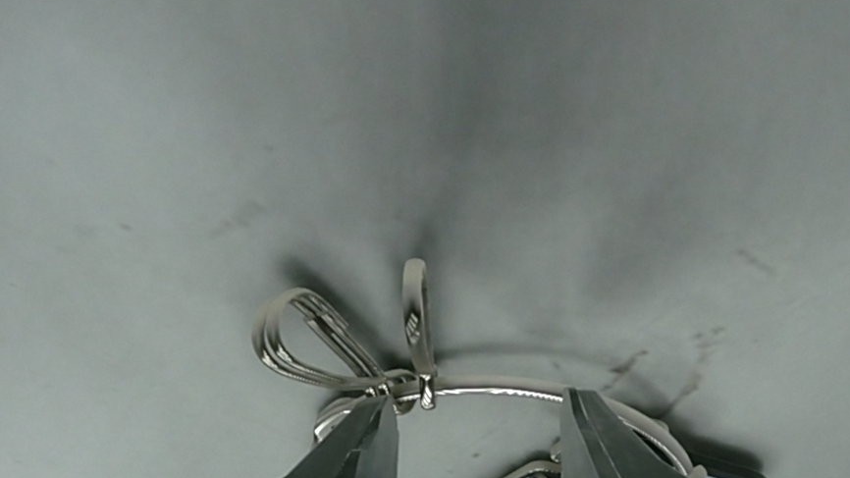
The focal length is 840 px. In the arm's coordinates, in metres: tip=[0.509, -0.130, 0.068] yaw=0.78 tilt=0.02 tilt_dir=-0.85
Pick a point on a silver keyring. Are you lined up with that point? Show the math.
Silver keyring: pixel (325, 327)
Where the gripper would land: (474, 306)
Error right in the image ≈ -0.026 m
Error up in the image ≈ 0.001 m
Image right, in the arm's axes = (cos(yaw), sin(yaw)) = (cos(0.78), sin(0.78)) = (0.711, 0.703)
Image up, in the arm's axes = (-sin(yaw), cos(yaw)) = (-0.703, 0.711)
Move = error right × image right + error up × image up = -0.026 × (0.711, 0.703) + 0.001 × (-0.703, 0.711) = (-0.019, -0.018) m
New position = tip + move = (0.509, -0.130) + (-0.019, -0.018) = (0.490, -0.148) m
Distance to move = √((-0.019)² + (-0.018)²) = 0.026 m
Lined up (within 0.02 m)? 0.026 ≥ 0.02, so no
